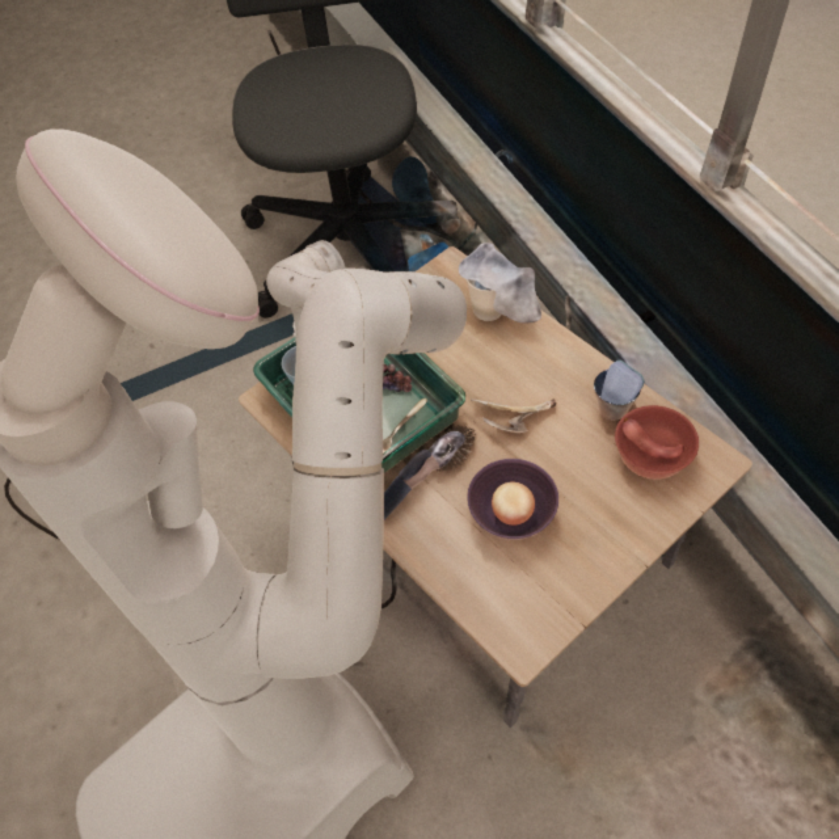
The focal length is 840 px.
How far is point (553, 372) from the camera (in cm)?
166.9
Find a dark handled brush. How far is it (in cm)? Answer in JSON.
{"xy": [408, 479], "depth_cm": 149.2}
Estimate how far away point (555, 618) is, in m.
1.384
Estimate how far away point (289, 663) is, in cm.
102.8
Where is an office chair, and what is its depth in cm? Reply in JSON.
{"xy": [374, 95], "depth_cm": 211.7}
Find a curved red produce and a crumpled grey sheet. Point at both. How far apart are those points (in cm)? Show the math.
Curved red produce: pixel (636, 430), depth ≈ 150.8 cm
Crumpled grey sheet: pixel (518, 292), depth ≈ 166.6 cm
Difference across the image ≈ 33.1 cm
Depth difference = 166.6 − 150.8 = 15.8 cm
Distance = √(difference across the image² + depth difference²) = √(33.1² + 15.8²) = 36.7 cm
